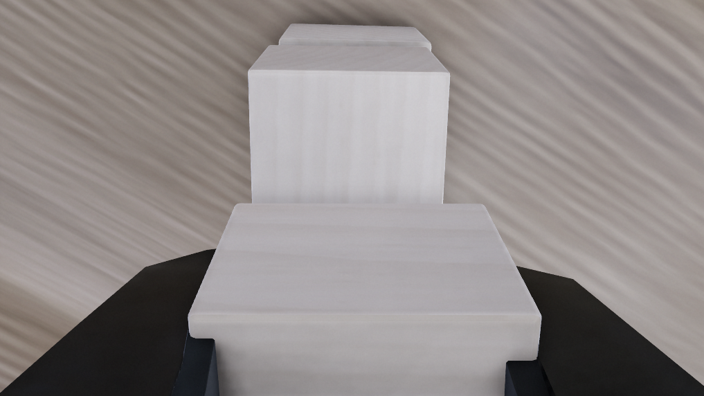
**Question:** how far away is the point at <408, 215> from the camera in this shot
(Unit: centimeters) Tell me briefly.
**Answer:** 8.7 cm, roughly.

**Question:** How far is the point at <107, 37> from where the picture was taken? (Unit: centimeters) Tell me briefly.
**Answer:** Roughly 16.5 cm from the viewpoint.

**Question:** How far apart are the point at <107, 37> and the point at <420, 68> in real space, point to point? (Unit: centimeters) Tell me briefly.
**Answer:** roughly 8.6 cm

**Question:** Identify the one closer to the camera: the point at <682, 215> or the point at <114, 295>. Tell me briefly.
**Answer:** The point at <114, 295>, it seems.

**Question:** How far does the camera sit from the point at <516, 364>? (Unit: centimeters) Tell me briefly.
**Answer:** Roughly 6.5 cm.

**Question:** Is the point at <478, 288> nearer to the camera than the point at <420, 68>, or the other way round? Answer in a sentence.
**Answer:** That's the point at <478, 288>.

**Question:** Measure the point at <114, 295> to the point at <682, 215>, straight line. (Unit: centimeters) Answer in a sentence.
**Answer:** It comes to 14.7 cm.

